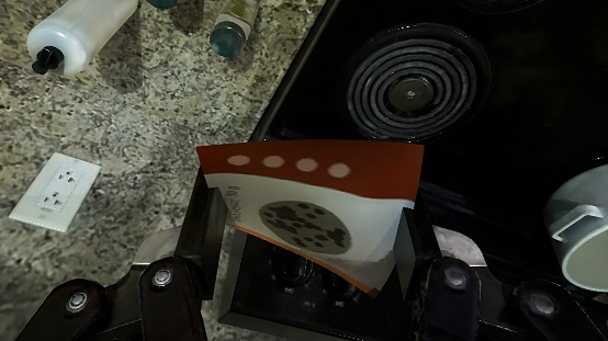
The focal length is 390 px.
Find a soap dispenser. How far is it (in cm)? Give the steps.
Position in the image: (65, 56)
Opposite edges: (64, 4), (100, 49)
Span in the image = √((100 - 64)² + (49 - 4)²) = 58 px
Real span ≈ 6.5 cm
Distance = focal length × real span / span in the image = 390 × 6.5 / 58 = 43.7 cm
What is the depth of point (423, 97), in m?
0.586
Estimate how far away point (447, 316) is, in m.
0.086
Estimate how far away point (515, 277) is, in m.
0.669
